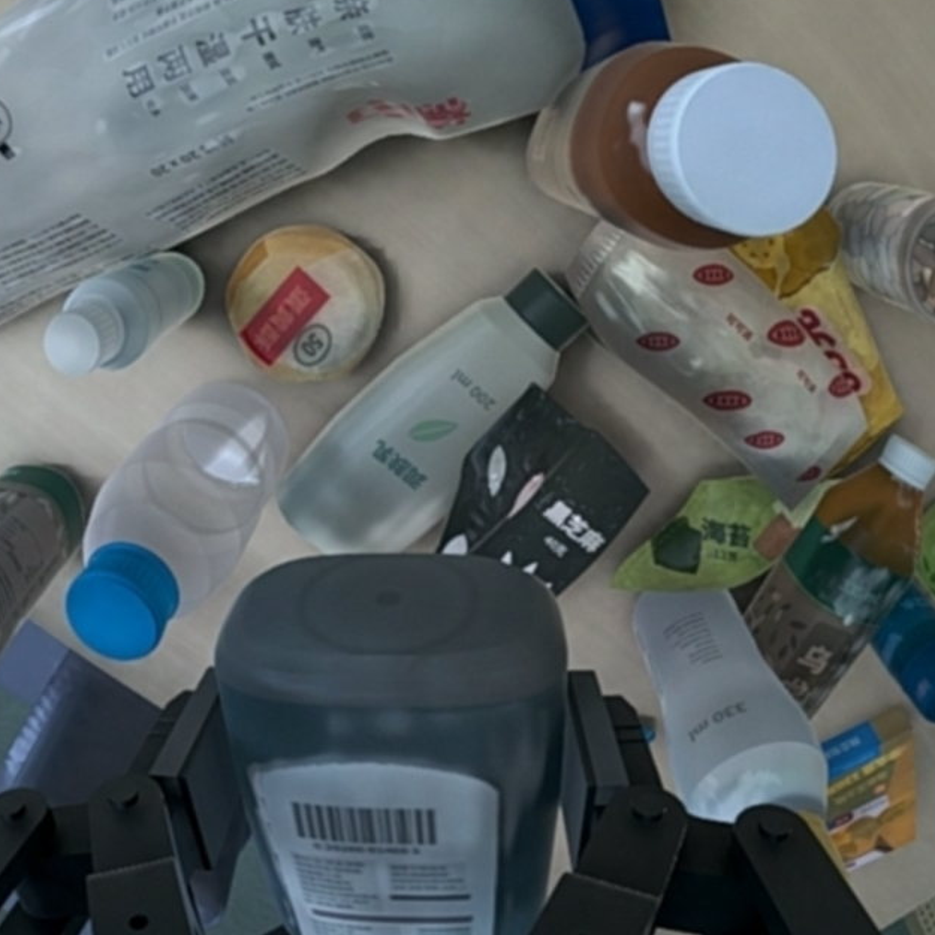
Query: How far sideways must you move the gripper to be aligned with the clear bottle at <232, 443>?
Result: 3.0 inches left
Query: What forward distance along the approach axis separates the fingertips from the white snack packet at <624, 286>?
Result: 6.6 inches
Query: Could you tell me the side and height adjustment to line the gripper up with the white snack packet at <624, 286>?
Result: 3.0 inches right and 3.1 inches up
Query: To center the gripper's aim on the clear bottle at <232, 443>, which vertical direction in the camera picture?
Result: up
